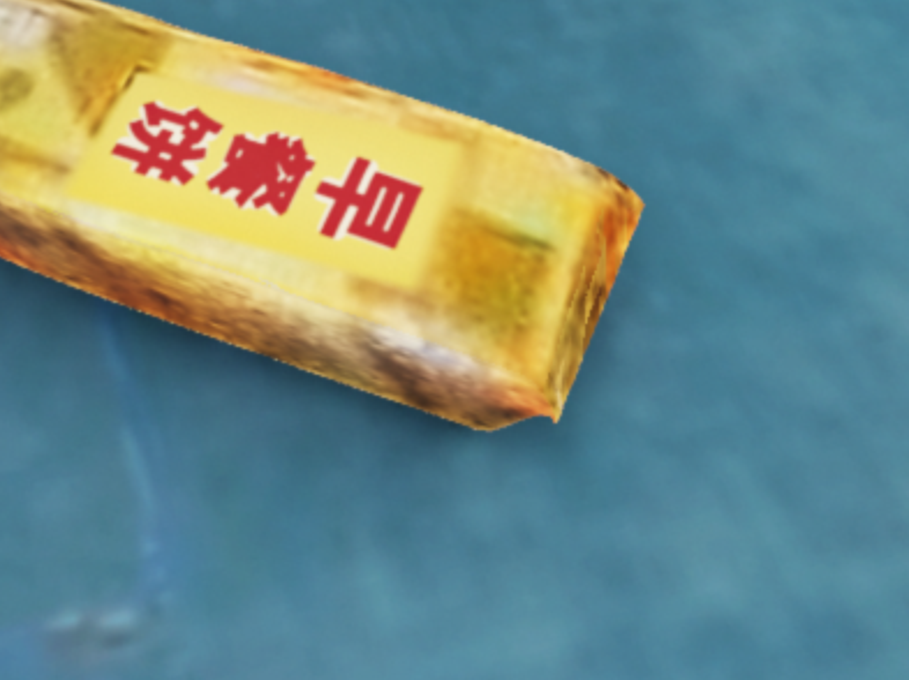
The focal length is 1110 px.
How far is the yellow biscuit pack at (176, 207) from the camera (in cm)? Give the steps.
True size ~ 6.7 cm
Endpoints: (140, 311), (234, 44)
Apparent size = sqrt((234 - 140)**2 + (311 - 44)**2) = 283 px
Distance from the camera = focal length * true size / apparent size = 1110 * 6.7 / 283 = 26.3 cm
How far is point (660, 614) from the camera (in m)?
0.245
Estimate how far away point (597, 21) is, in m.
0.326
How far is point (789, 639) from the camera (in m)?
0.244
